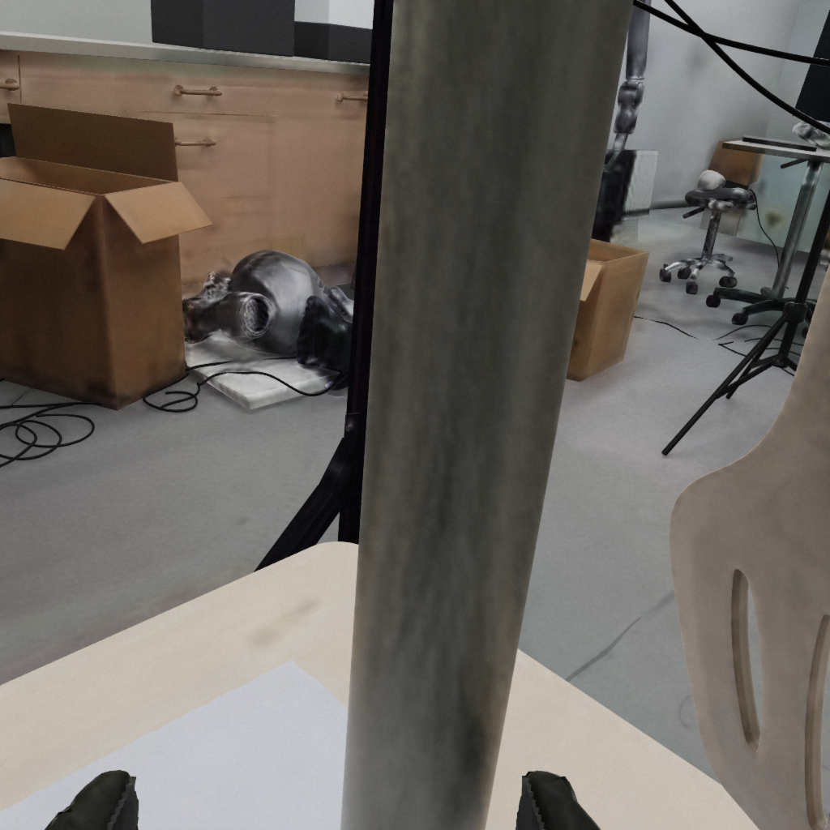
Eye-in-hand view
**How far vertically does the spot at [823, 331] sit from the gripper's forward line, in the gripper's own frame? (Unit: mm) Answer in JSON. Count down as positive.**
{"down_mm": -52}

**For the next grasp on the spot at [298, 583], shift left or shift right? Answer in JSON.**
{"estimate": "left"}

**fingertips to the spot at [256, 729] under 430 millimetres? Answer in JSON.**
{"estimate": true}

**How far forward until the jaws are level with the spot at [298, 583]? (Unit: mm) Answer in JSON.**
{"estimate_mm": 272}

